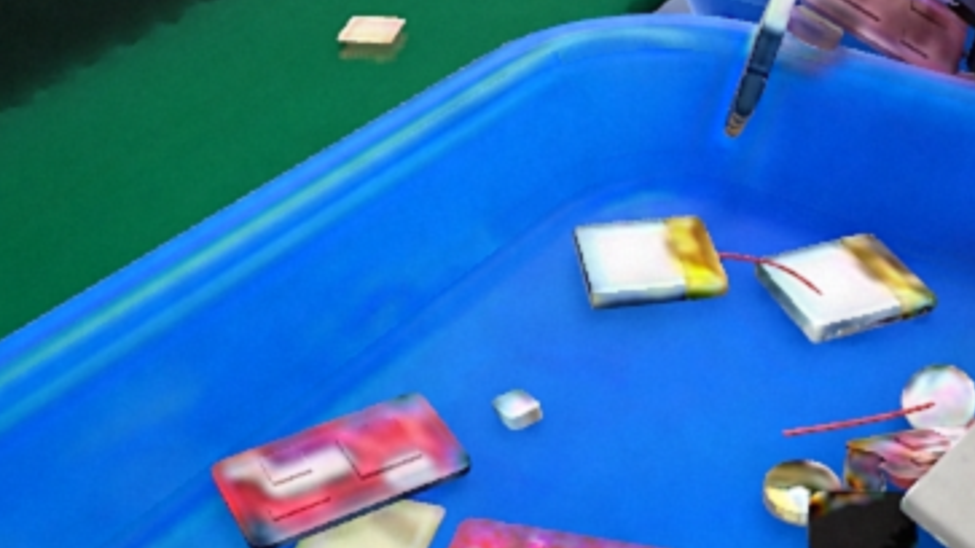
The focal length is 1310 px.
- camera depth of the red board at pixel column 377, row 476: 6.3 in
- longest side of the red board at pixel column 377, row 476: 1.1 in
